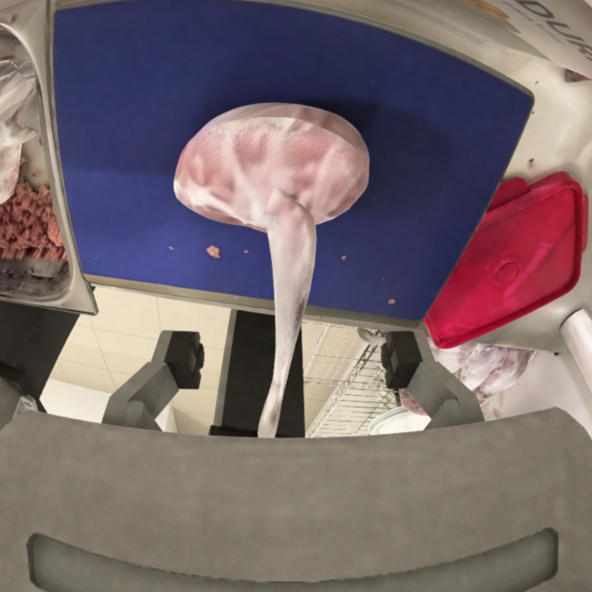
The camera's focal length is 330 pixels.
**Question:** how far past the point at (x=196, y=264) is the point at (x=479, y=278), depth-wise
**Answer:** ~0.143 meters

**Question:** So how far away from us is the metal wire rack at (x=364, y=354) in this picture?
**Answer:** ~0.741 meters

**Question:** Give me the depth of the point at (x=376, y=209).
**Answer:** ~0.218 meters

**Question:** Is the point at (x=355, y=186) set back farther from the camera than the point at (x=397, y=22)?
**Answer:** nope

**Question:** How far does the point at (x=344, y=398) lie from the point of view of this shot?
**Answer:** ~1.973 meters

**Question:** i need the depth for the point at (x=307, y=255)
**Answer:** ~0.155 meters

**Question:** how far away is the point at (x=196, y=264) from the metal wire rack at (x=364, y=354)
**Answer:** ~0.568 meters

